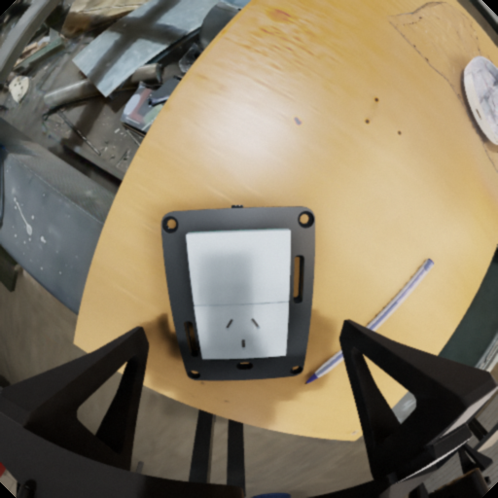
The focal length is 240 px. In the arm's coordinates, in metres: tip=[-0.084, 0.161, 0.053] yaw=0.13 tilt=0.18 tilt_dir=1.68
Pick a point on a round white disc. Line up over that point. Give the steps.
Round white disc: pixel (489, 136)
Where the gripper would land: (243, 321)
Gap right in the image ≈ 0.234 m
Gap up in the image ≈ 0.138 m
Image right, in the arm's axes = (cos(yaw), sin(yaw)) = (cos(0.13), sin(0.13)) = (0.992, 0.130)
Image up, in the arm's axes = (-sin(yaw), cos(yaw)) = (-0.130, 0.992)
Move = gap right × image right + gap up × image up = 0.234 × (0.992, 0.130) + 0.138 × (-0.130, 0.992) = (0.214, 0.167) m
Goal = tip + move = (-0.084, 0.161) + (0.214, 0.167) = (0.130, 0.328) m
Length of the move = √(0.214² + 0.167²) = 0.271 m
Lined up already (within 0.02 m)? 0.271 ≥ 0.02, so no
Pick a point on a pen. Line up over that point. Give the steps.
Pen: pixel (397, 300)
Where the gripper would land: (243, 321)
Gap right in the image ≈ 0.120 m
Gap up in the image ≈ -0.010 m (measured in the arm's xy plane; from this camera angle, the point appears above the landing spot)
Image right, in the arm's axes = (cos(yaw), sin(yaw)) = (cos(0.13), sin(0.13)) = (0.992, 0.130)
Image up, in the arm's axes = (-sin(yaw), cos(yaw)) = (-0.130, 0.992)
Move = gap right × image right + gap up × image up = 0.120 × (0.992, 0.130) + (-0.010) × (-0.130, 0.992) = (0.120, 0.006) m
Goal = tip + move = (-0.084, 0.161) + (0.120, 0.006) = (0.036, 0.167) m
Length of the move = √(0.120² + 0.006²) = 0.120 m
Lined up already (within 0.02 m)? 0.120 ≥ 0.02, so no
